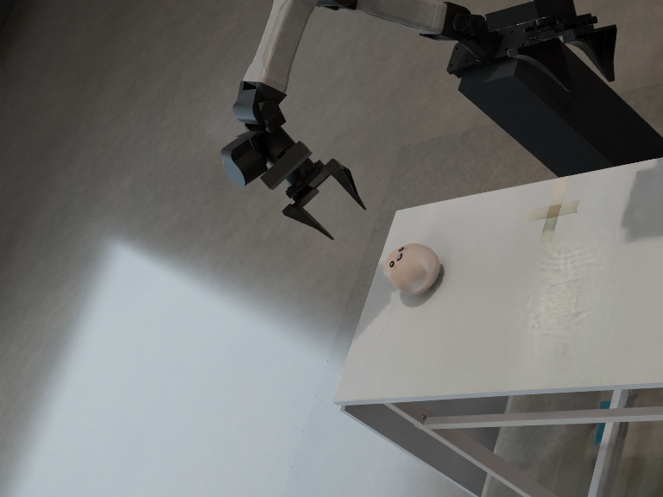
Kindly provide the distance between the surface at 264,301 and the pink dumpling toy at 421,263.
6.1 feet

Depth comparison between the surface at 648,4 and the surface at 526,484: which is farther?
the surface at 648,4

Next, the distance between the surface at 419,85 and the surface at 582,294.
7.0 feet

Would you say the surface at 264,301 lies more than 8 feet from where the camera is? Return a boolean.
true

